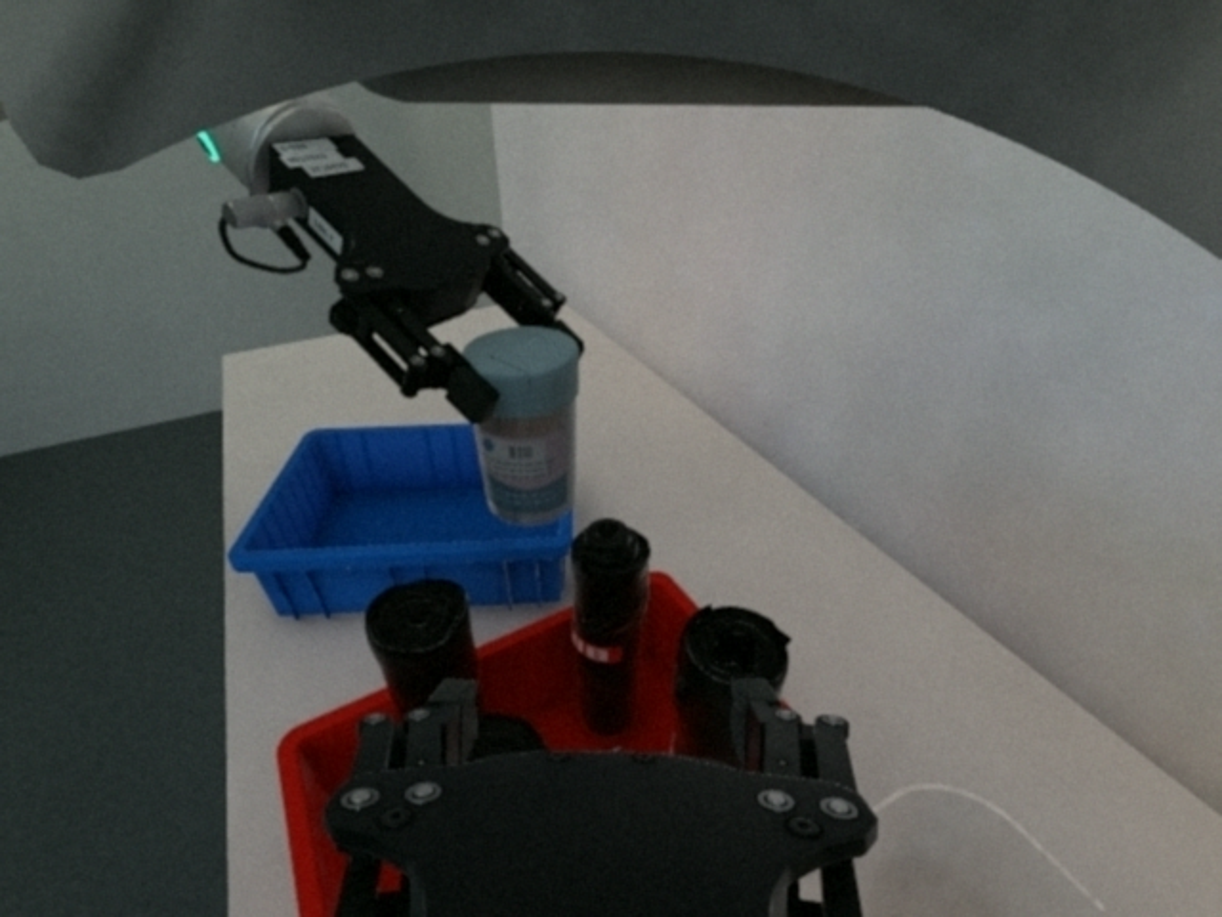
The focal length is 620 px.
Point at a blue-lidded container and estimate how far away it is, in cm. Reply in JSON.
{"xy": [541, 447], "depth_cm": 26.2}
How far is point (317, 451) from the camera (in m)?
0.56
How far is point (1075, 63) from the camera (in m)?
0.01
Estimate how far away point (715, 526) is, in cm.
56.3
